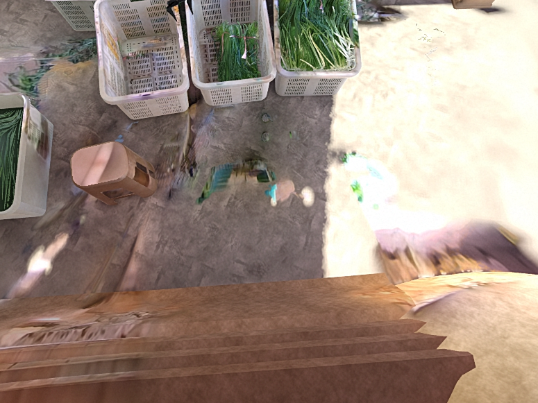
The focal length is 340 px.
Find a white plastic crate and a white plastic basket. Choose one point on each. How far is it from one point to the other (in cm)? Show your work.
White plastic crate: pixel (110, 63), depth ≈ 200.9 cm
White plastic basket: pixel (257, 7), depth ≈ 215.4 cm
Offset across the image ≈ 97.0 cm
Depth offset = 215.4 − 200.9 = 14.5 cm
Distance = √(offset across the image² + depth offset²) = √(97.0² + 14.5²) = 98.1 cm
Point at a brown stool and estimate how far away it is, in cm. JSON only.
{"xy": [94, 168], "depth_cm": 162.4}
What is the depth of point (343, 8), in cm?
199.3
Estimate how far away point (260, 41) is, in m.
2.218
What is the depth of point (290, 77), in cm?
186.4
